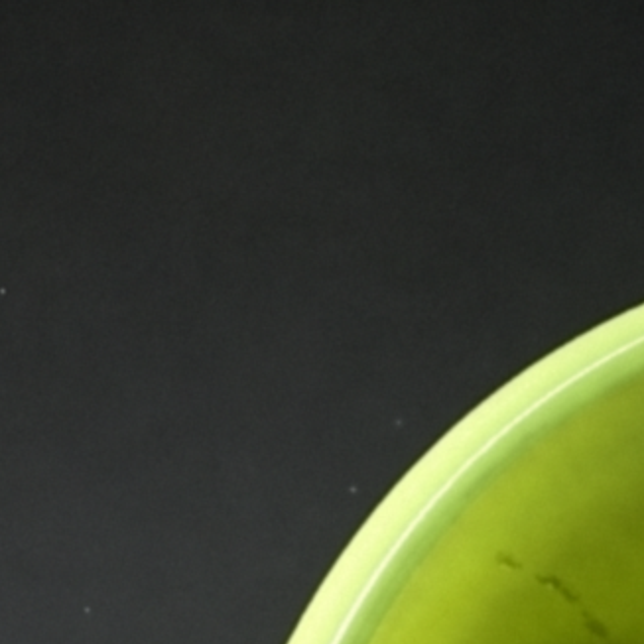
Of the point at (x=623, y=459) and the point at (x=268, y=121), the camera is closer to the point at (x=623, y=459).
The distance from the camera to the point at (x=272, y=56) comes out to 200 millimeters.
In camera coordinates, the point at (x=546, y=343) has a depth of 181 millimeters.
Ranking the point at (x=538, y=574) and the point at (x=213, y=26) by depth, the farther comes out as the point at (x=213, y=26).
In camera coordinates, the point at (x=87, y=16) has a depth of 201 millimeters.
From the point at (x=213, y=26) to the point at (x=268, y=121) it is 18 millimeters.
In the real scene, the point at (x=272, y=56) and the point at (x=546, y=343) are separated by 58 millimeters, point to point.
